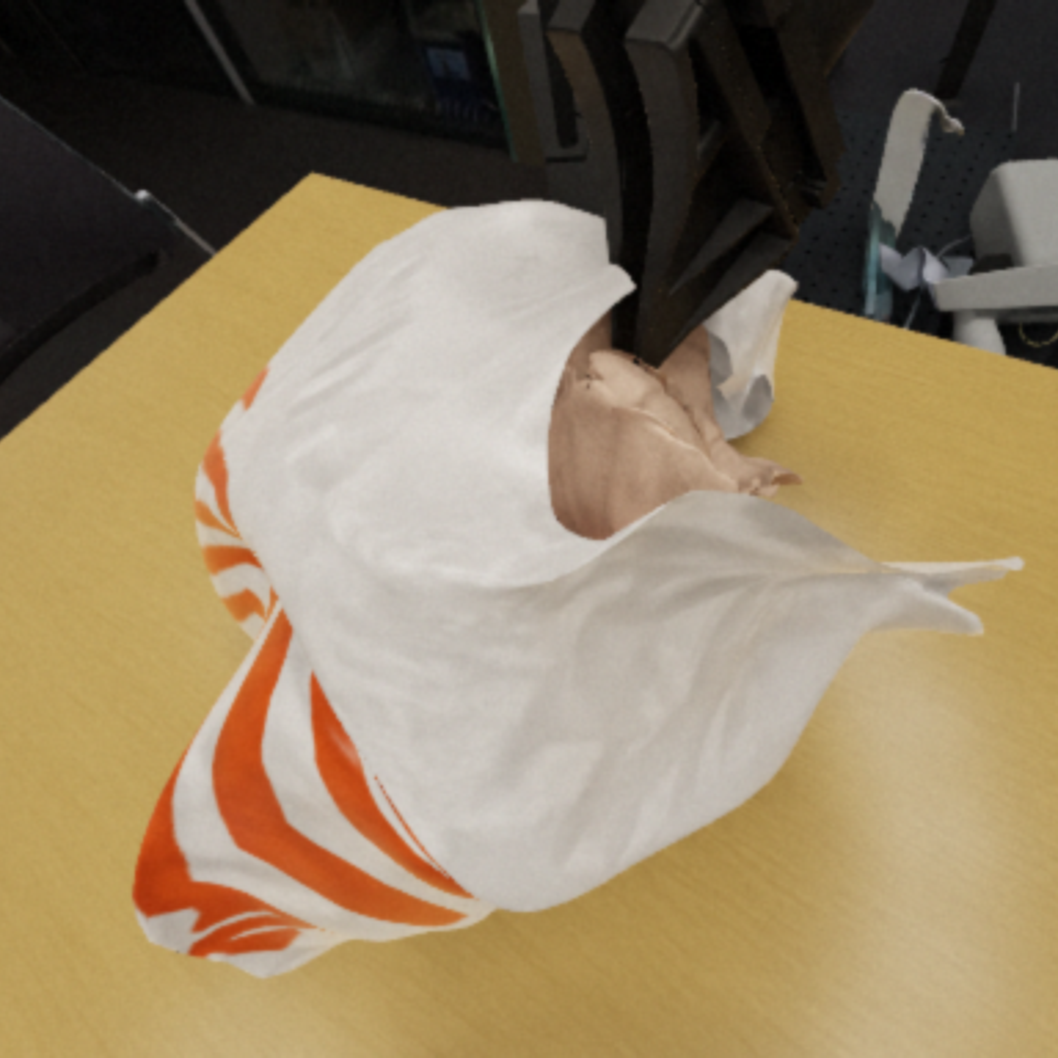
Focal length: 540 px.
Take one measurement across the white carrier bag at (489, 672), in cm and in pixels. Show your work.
Physical span ≈ 21.5 cm
Edges: (209, 444), (688, 834)
Span in pixels = sqrt((688 - 209)^2 + (834 - 444)^2) = 618 px
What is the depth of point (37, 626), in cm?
42.2
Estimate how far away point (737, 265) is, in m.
0.228
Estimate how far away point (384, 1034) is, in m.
0.277
